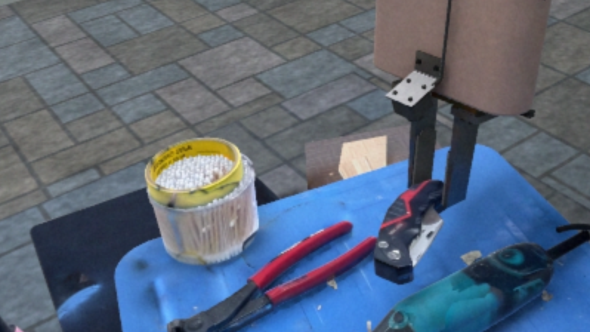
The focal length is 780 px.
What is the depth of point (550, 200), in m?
1.560
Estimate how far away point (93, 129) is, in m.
1.916
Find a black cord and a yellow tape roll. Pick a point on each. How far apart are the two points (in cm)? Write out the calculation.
Black cord: at (571, 227), depth ≈ 68.1 cm
Yellow tape roll: at (160, 162), depth ≈ 73.9 cm
Gap in the image plane ≈ 38.0 cm
Depth gap = 73.9 - 68.1 = 5.8 cm
Distance = √(gap in the image plane² + depth gap²) = √(38.0² + 5.8²) = 38.4 cm
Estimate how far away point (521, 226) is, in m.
0.748
